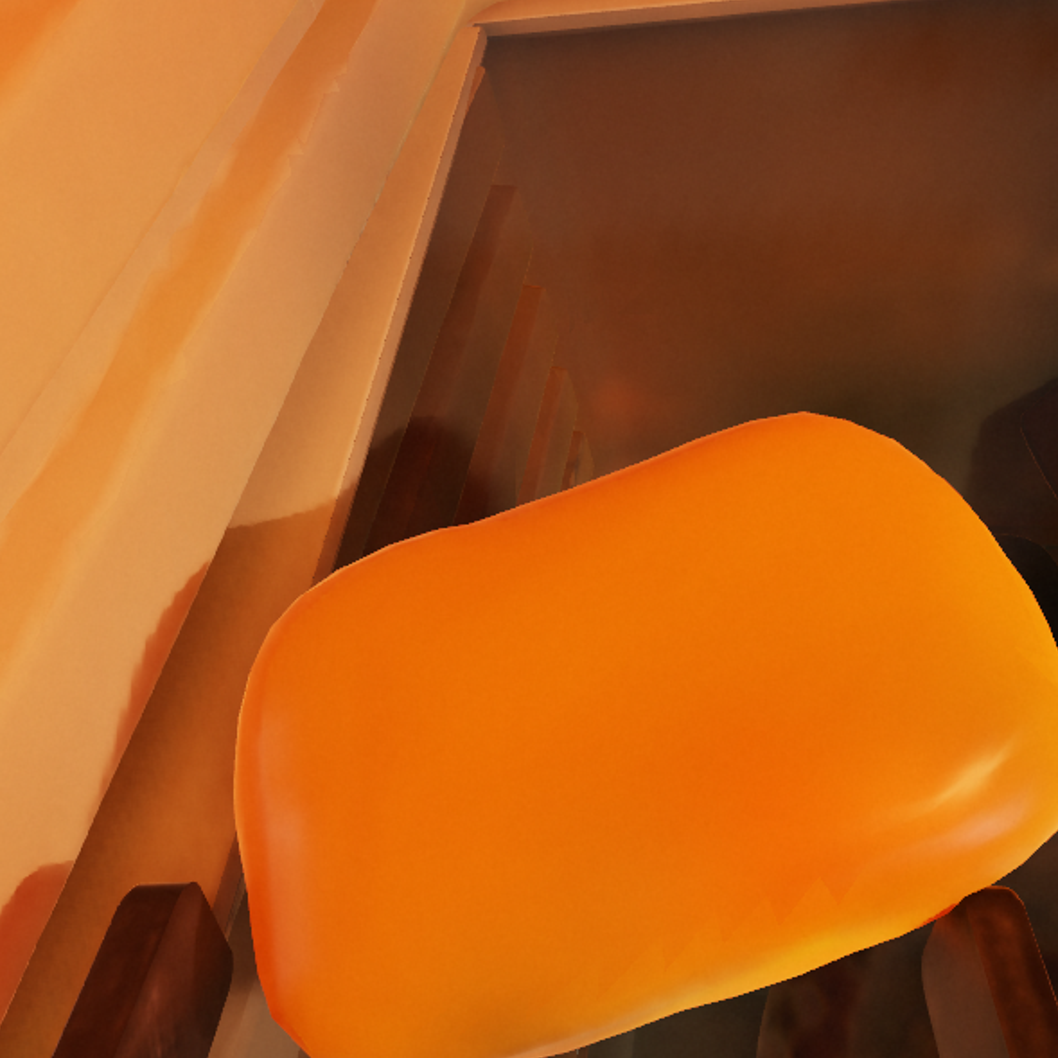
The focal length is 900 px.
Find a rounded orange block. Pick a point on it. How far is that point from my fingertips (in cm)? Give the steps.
Where the fingertips would meet: at (578, 821), depth: about 11.8 cm
Rounded orange block: at (816, 708), depth: about 9.6 cm
Ahead = object depth - fingertip depth = 9.6 - 11.8 = -2.2 cm
Right of the fingertips: about 2.7 cm
Down from the fingertips: about -2.1 cm
Total distance = sqrt(ahead^2 + right^2 + down^2) = sqrt((-2.2)^2 + 2.7^2 + (-2.1)^2) = 4.1 cm
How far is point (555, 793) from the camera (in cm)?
9.3
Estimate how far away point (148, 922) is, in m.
0.097
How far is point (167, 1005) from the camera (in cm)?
9.7
